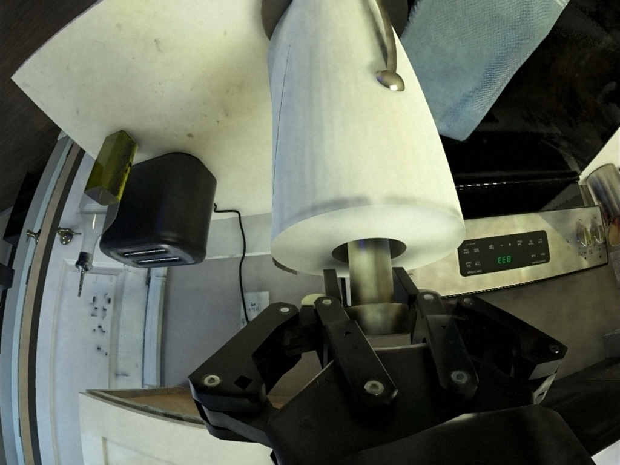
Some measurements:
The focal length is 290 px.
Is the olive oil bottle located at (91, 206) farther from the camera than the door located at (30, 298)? No
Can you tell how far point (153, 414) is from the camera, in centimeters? Point (153, 414) appears at a camera distance of 33.6cm.
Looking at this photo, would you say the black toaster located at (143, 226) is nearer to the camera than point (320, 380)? No
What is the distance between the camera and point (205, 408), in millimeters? From the viewpoint of this photo, point (205, 408) is 75mm away.
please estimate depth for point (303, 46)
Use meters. Point (303, 46) is at a depth of 0.169m.
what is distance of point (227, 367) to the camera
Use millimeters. The distance from the camera to point (227, 367) is 83mm.
